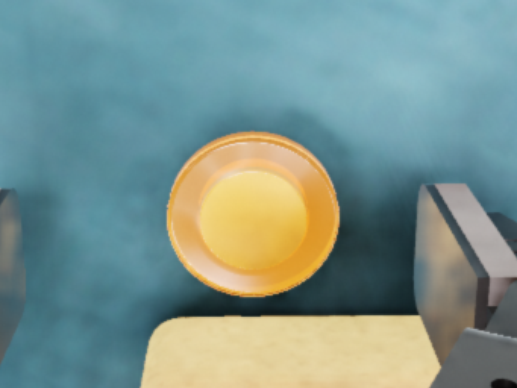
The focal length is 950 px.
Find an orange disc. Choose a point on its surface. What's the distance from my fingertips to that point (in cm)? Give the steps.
Where the fingertips would meet: pixel (221, 243), depth ≈ 15.5 cm
Orange disc: pixel (250, 196), depth ≈ 15.9 cm
Ahead = object depth - fingertip depth = 15.9 - 15.5 = 0.4 cm
Right of the fingertips ≈ 0.5 cm
Down from the fingertips ≈ -0.7 cm
Straight-line distance = sqrt(ahead^2 + right^2 + down^2) = sqrt(0.4^2 + 0.5^2 + (-0.7)^2) = 0.9 cm
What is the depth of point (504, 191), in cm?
16.8
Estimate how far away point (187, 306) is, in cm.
17.2
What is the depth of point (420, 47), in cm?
15.9
